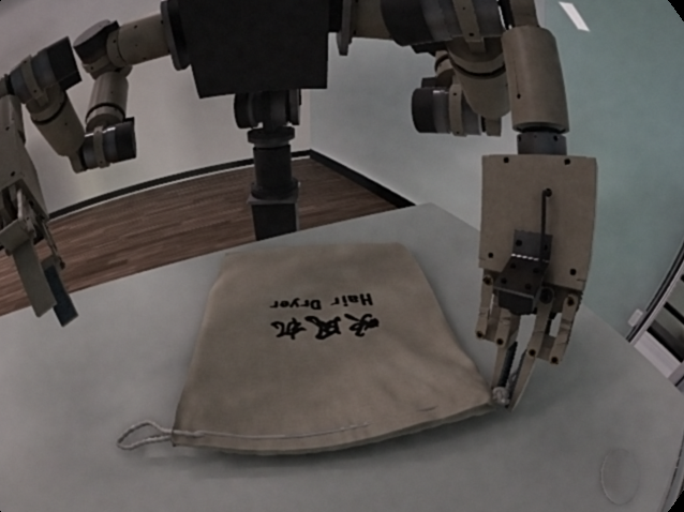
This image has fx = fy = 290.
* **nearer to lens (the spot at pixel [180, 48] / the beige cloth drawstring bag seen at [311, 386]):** beige cloth drawstring bag seen at [311, 386]
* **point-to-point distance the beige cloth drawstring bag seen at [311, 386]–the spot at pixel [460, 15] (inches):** 12.1
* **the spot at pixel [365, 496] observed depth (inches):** 6.2
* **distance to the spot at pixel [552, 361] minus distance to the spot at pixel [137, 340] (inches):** -4.0
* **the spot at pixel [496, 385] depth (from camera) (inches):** 7.8
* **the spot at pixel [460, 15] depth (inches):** 5.7
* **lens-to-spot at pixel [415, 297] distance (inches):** 12.4
